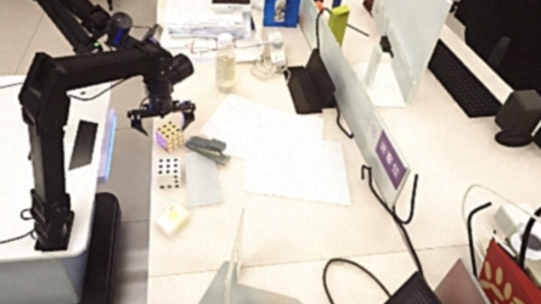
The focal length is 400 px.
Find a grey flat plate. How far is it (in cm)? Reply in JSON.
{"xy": [202, 173], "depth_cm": 107.4}
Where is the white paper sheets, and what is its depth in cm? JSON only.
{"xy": [241, 116], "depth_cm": 124.3}
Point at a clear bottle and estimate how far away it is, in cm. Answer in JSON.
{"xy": [226, 83], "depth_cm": 130.7}
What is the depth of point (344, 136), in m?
1.18
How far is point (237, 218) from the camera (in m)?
0.98
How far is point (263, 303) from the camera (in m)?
0.82
